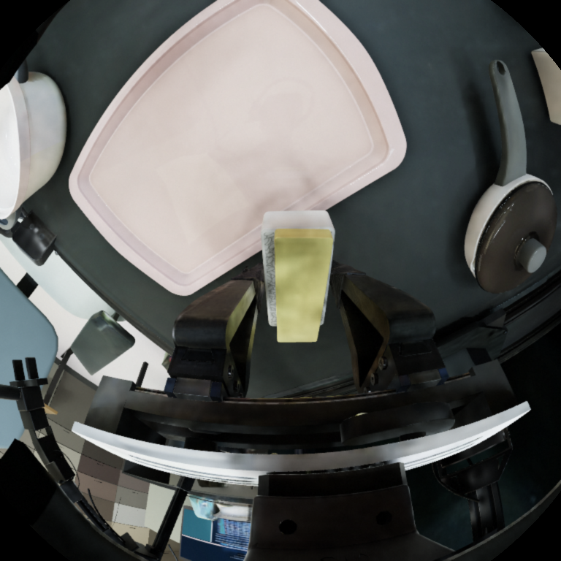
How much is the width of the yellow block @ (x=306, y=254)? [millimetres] 26
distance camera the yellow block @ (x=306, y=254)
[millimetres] 109
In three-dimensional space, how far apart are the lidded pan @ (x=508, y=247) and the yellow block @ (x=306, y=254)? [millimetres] 166
